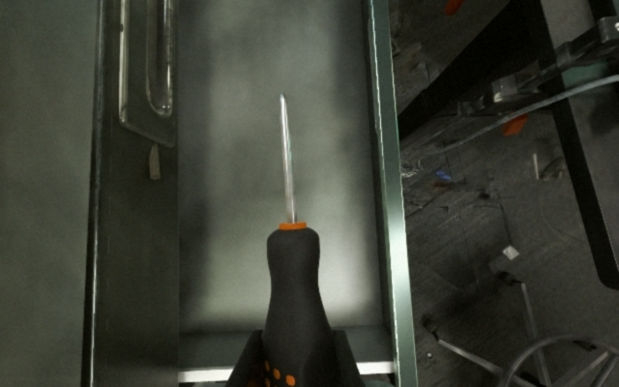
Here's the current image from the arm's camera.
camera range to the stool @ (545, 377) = 0.715 m.
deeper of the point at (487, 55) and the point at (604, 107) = The point at (487, 55).
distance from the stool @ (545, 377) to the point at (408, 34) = 1.482 m.
